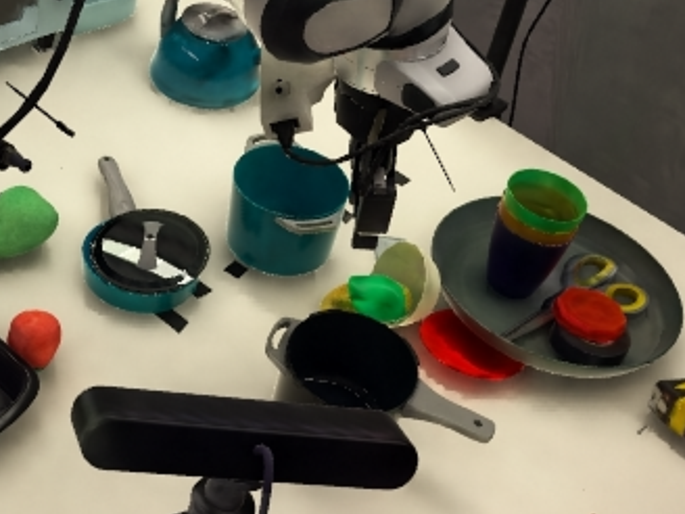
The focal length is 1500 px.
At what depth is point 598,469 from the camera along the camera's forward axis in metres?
1.339

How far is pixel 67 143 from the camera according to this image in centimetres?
154.6

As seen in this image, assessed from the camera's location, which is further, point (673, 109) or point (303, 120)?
point (673, 109)

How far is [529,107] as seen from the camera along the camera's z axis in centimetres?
224.7

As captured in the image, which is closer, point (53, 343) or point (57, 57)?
point (57, 57)

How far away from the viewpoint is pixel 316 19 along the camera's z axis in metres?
1.050

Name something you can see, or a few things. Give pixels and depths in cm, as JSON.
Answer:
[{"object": "teal frying pan", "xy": [105, 289], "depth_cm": 136.2}, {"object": "green toy pear", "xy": [34, 226], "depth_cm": 137.3}, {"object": "black pot", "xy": [364, 347], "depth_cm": 131.8}]

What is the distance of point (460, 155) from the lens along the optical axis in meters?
1.661

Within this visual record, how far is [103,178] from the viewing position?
4.965 ft

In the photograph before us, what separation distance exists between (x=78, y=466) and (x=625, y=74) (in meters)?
1.171

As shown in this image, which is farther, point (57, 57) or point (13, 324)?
point (13, 324)

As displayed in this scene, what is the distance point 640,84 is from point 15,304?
1.083m

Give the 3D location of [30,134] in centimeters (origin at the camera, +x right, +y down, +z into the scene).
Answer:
(-32.5, -12.7, 154.5)

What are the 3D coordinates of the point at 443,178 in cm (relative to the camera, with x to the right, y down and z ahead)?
(10.8, -8.4, 162.3)

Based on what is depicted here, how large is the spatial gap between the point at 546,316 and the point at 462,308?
10.1 centimetres

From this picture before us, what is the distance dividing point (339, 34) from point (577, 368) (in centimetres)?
45.2

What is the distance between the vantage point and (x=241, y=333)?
1.381 m

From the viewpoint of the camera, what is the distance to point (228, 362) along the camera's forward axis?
1.349m
